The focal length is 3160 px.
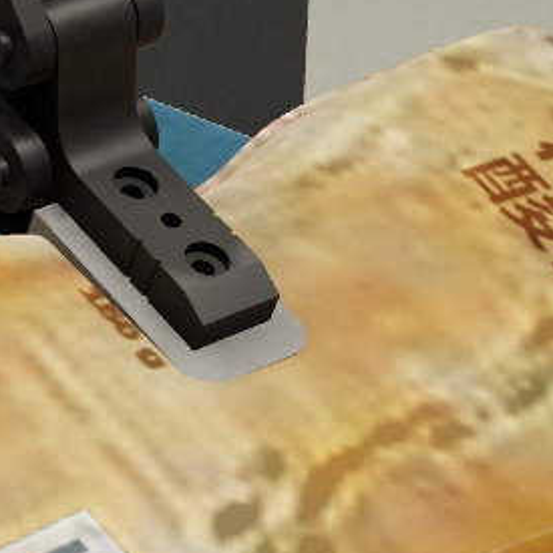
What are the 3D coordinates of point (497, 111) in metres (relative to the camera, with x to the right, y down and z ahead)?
(0.034, -0.025, 0.482)

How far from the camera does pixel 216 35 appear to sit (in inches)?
40.44

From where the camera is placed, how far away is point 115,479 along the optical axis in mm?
400

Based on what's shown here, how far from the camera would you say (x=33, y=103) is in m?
0.434

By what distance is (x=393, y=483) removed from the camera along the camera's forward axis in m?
0.416

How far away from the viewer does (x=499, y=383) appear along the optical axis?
43.7cm

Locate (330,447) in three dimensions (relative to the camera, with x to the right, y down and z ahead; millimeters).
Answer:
(7, 23, 418)

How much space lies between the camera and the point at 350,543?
0.406 meters

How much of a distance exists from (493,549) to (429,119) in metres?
0.087

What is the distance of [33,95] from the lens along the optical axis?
43.4 centimetres

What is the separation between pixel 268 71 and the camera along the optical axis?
1.060m

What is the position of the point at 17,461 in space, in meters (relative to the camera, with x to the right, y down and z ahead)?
(-0.032, 0.023, 0.396)

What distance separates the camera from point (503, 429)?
43.0 cm
